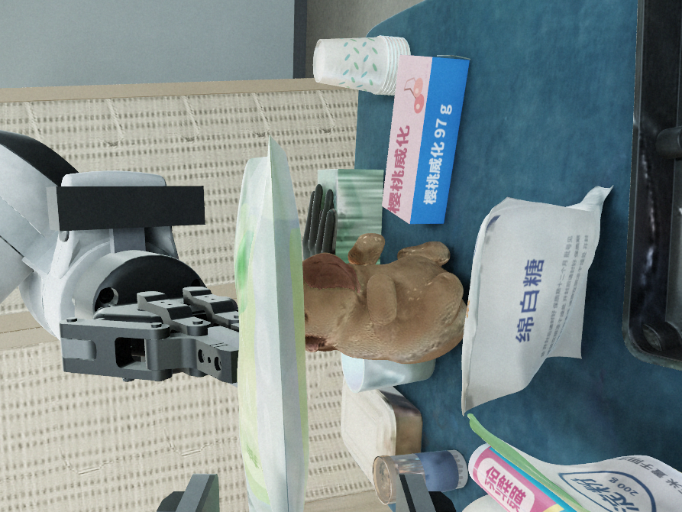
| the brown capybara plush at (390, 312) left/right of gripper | Right |
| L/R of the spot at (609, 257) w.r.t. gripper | Right |
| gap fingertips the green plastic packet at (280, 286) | 2.6 inches |
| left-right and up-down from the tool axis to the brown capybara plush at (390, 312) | Right: 2.9 inches, down: 1.4 inches |
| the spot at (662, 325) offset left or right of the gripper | Right: 9.3 inches |
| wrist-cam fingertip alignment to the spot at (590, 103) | Right: 8.7 inches, up: 6.1 inches |
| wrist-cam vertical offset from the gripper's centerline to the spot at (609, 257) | Up: 1.4 inches |
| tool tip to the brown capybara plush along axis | 16.8 inches |
